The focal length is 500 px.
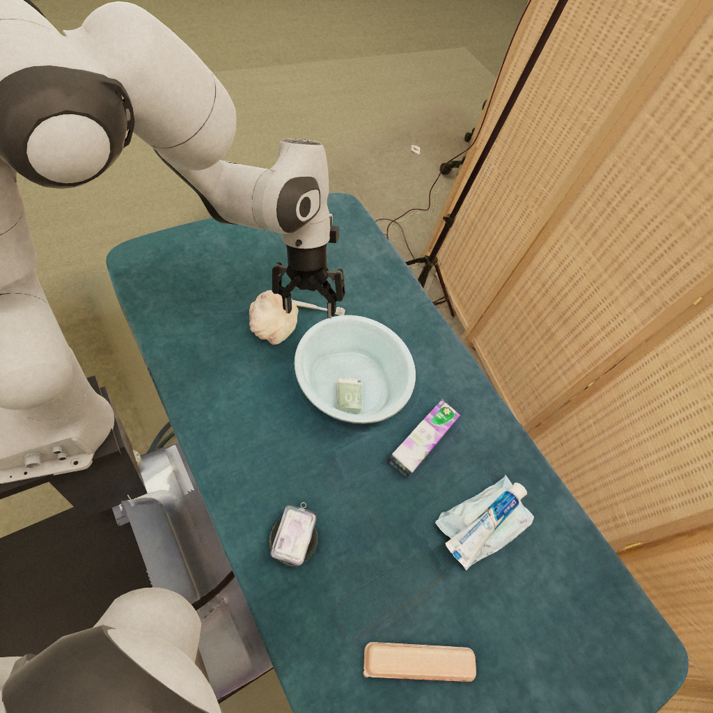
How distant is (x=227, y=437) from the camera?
100.2cm

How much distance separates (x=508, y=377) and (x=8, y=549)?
5.728 ft

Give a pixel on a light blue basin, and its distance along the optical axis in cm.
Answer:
(334,350), 115.4 cm

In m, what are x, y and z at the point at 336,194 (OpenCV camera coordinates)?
(-0.058, -0.470, 1.445)

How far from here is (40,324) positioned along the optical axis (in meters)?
0.623

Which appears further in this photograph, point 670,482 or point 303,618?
point 670,482

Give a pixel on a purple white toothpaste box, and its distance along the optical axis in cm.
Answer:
(433, 433), 105.9 cm

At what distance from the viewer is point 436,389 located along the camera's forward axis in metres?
1.167

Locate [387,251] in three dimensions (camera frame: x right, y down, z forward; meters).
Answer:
(0.085, -0.290, 1.369)

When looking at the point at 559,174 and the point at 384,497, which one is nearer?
the point at 384,497

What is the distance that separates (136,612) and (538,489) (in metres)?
0.862

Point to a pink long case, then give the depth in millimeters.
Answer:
(390, 659), 839 millimeters

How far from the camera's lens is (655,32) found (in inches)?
48.16

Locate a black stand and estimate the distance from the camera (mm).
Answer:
(530, 64), 1371 mm

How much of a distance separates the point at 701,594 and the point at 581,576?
0.530 m

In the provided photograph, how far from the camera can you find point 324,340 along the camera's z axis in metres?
1.119

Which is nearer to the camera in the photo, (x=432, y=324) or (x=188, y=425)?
(x=188, y=425)

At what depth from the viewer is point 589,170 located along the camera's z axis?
1477 millimetres

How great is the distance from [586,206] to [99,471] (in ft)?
4.882

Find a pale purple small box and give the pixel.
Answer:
(301, 519)

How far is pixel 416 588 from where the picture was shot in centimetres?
92.9

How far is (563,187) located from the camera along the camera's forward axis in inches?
62.09
